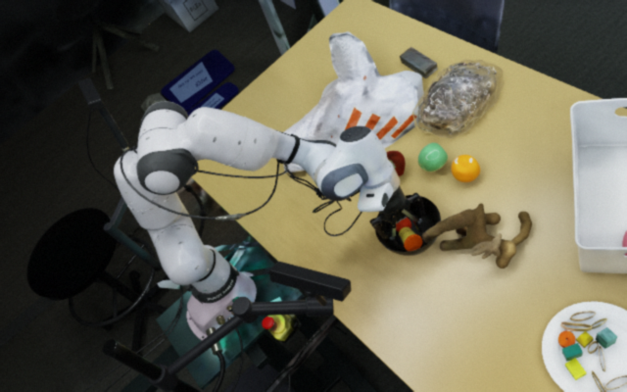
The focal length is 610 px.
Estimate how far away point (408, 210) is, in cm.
151.1
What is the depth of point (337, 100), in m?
1.826
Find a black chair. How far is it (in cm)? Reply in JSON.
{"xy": [71, 243], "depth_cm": 259.8}
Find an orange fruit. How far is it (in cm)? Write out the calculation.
Position in the image: (461, 171)
Opposite edges: (451, 168), (479, 168)
Size in the image = 479 - 451 = 28 px
Actual size ≈ 7.1 cm
Distance = focal length · actual size / size in the image = 610 · 7.1 / 28 = 154.7 cm
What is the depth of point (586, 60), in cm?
296.5
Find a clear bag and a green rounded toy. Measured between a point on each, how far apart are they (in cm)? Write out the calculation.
Clear bag: at (464, 101), depth ≈ 167.3 cm
Green rounded toy: at (436, 159), depth ≈ 163.3 cm
Difference in the image plane ≈ 18.3 cm
Depth difference = 167.3 - 163.3 = 4.0 cm
Straight-line distance = √(difference in the image plane² + depth difference²) = √(18.3² + 4.0²) = 18.7 cm
